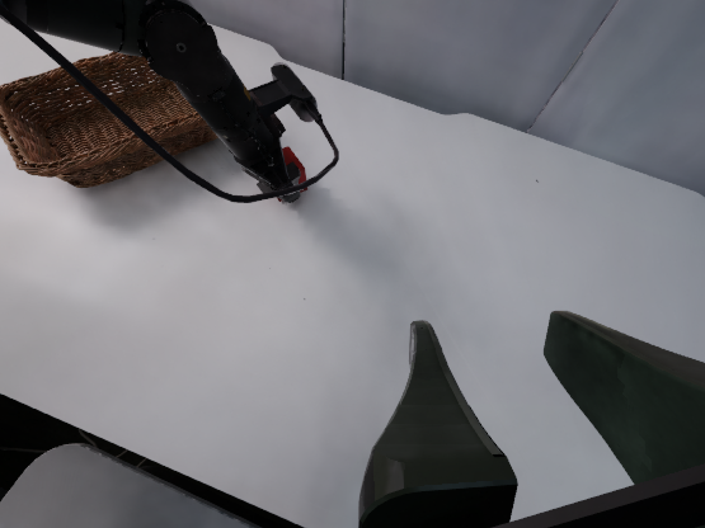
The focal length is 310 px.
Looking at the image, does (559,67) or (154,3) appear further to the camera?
(559,67)

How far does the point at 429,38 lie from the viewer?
1.818 feet

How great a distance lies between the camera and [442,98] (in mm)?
634

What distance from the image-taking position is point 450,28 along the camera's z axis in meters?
0.529

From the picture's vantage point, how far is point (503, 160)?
0.561 m

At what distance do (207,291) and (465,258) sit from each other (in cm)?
36.7

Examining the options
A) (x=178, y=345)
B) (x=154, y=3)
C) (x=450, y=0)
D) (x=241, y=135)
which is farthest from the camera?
(x=450, y=0)

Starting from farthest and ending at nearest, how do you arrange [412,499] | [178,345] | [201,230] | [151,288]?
[201,230] → [151,288] → [178,345] → [412,499]

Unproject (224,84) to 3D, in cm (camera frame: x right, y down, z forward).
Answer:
(-11.9, -17.1, 30.9)

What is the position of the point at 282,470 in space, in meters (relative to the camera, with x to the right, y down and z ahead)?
(-0.073, 0.223, 0.340)

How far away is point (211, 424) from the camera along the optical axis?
357 mm

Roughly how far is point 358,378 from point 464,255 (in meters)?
0.240

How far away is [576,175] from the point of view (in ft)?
1.820

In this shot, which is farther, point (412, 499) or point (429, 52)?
point (429, 52)

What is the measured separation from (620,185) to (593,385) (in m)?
0.647

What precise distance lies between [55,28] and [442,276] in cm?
43.9

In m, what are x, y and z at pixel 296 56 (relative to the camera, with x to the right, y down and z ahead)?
(-0.114, -0.445, 0.689)

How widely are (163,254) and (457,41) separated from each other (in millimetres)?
587

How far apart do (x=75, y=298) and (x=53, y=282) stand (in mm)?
39

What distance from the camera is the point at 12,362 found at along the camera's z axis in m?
0.379

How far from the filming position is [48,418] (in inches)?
39.78

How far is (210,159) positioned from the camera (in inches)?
20.62

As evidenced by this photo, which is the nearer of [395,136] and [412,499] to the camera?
[412,499]
